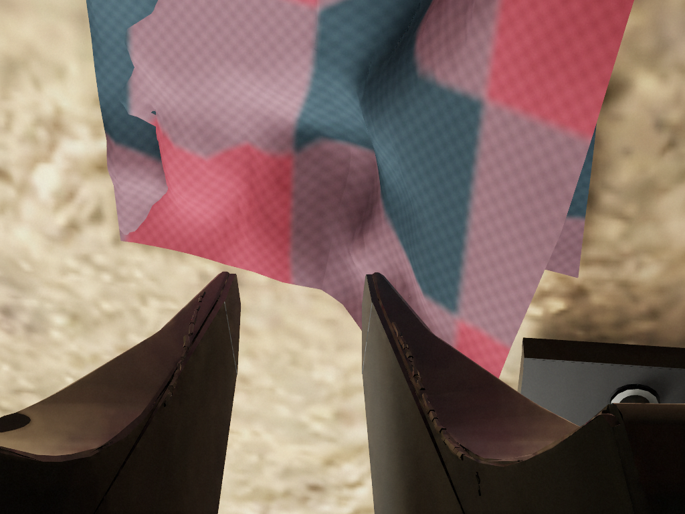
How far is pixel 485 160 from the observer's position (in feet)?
0.56

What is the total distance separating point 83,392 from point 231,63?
0.474 feet

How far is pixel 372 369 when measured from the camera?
0.13 meters

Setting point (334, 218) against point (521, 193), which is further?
point (334, 218)

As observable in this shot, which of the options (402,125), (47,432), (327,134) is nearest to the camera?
(47,432)

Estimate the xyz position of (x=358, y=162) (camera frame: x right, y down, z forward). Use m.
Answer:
(0.005, -0.028, 0.236)

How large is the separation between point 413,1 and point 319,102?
39mm

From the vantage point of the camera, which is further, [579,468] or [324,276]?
[324,276]

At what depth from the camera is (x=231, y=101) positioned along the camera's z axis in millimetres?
227

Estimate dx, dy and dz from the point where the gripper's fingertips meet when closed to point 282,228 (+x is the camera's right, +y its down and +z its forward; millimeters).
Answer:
(-10, -10, 98)

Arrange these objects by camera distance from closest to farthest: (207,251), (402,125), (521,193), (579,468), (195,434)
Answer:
(579,468)
(195,434)
(521,193)
(402,125)
(207,251)

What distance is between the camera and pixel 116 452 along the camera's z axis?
7.1 cm

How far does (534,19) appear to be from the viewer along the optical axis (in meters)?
0.15

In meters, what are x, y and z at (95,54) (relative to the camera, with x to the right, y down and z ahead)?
(-0.072, -0.059, 0.234)

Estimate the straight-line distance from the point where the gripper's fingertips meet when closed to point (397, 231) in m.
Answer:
0.07

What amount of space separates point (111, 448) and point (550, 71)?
0.11 m

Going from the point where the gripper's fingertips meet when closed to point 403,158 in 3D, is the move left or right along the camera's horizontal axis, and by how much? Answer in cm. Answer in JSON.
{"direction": "right", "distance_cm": 2.2}

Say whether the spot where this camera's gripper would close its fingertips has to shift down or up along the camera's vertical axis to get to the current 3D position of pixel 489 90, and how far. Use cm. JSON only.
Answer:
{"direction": "up", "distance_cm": 3.5}

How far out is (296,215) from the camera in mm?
242

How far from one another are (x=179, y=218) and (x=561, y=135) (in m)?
0.14

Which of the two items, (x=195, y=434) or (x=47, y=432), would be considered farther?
(x=195, y=434)

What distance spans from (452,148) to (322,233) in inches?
3.02

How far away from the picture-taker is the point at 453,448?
0.07 metres

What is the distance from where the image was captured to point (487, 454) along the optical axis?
0.208 feet

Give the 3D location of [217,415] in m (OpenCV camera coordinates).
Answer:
(-0.020, 0.025, 0.126)

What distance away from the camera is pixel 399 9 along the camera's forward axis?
7.79 inches
